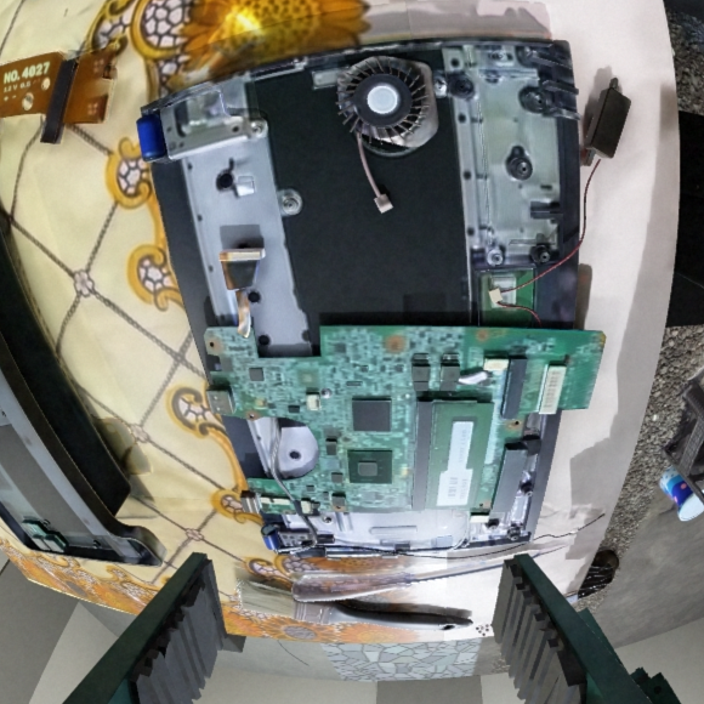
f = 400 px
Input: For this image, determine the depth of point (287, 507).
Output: 8.7 inches
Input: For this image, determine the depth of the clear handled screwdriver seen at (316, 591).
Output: 10.1 inches
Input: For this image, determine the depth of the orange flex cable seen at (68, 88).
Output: 5.2 inches
